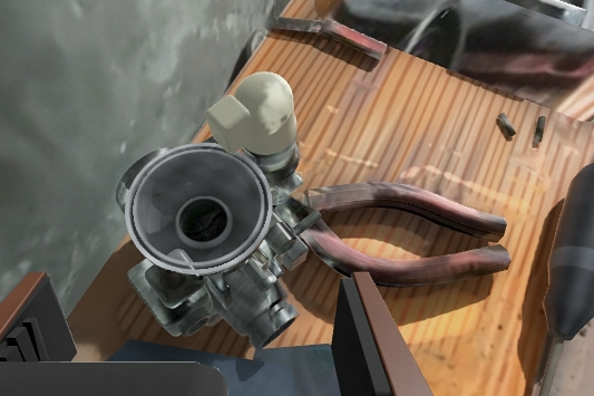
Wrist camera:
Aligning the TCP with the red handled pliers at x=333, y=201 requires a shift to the right.
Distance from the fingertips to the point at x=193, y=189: 7 cm.
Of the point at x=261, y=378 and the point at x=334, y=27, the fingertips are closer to the point at x=261, y=378.
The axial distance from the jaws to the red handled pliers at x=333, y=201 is 11 cm.
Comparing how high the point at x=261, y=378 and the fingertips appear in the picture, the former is lower.
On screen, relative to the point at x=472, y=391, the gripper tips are higher.
